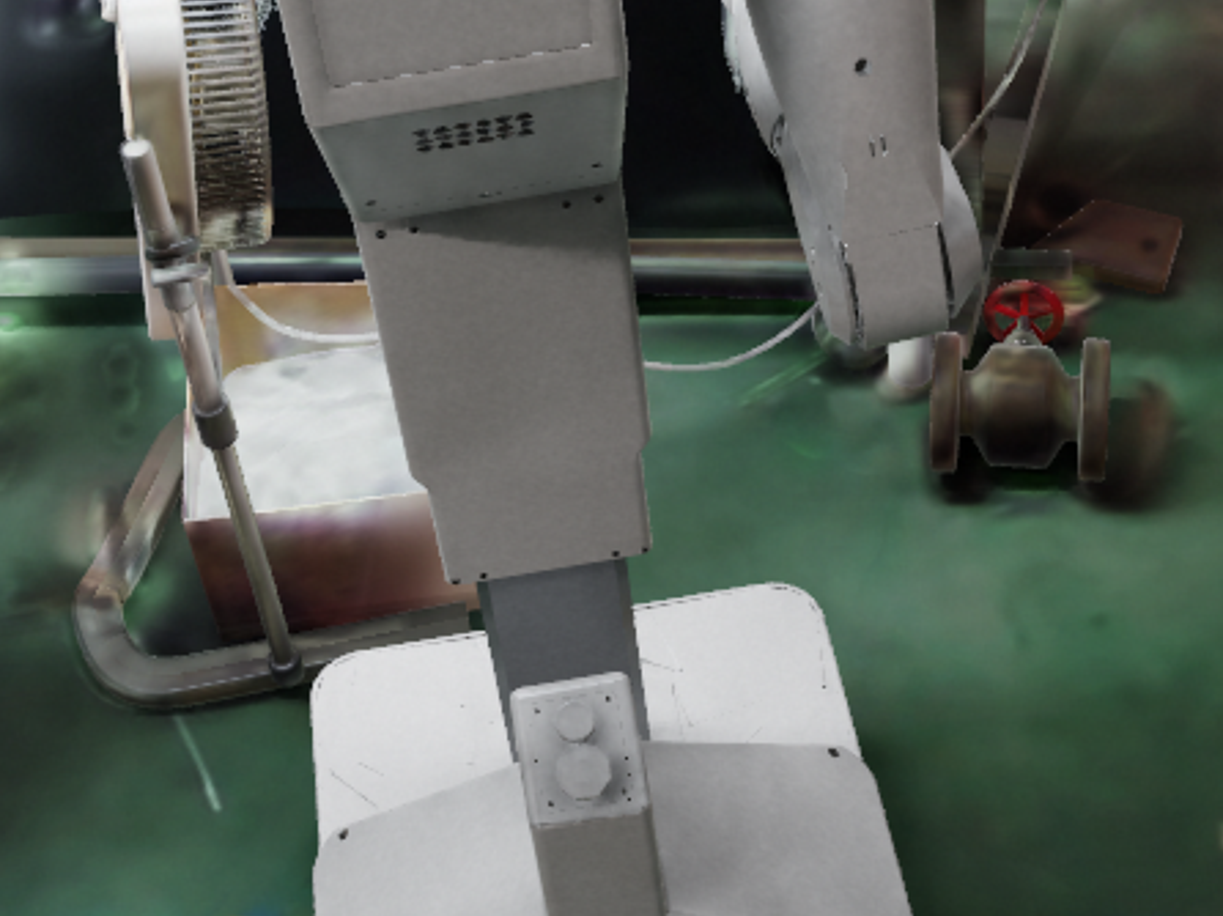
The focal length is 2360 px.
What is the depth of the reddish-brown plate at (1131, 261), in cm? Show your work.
Actual size: about 14.7 cm
Edges: (1055, 228), (1173, 257)
Size in pixels = sqrt((1173 - 1055)^2 + (257 - 228)^2) = 122 px
Depth = focal length * actual size / size in pixels = 2360 * 14.7 / 122 = 284.4 cm
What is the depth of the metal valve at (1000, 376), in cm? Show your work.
Actual size: about 19.0 cm
Edges: (932, 373), (1110, 382)
Size in pixels = sqrt((1110 - 932)^2 + (382 - 373)^2) = 178 px
Depth = focal length * actual size / size in pixels = 2360 * 19.0 / 178 = 251.9 cm
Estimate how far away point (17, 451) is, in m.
2.898
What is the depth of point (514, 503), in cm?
179.3
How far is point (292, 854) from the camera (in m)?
2.419
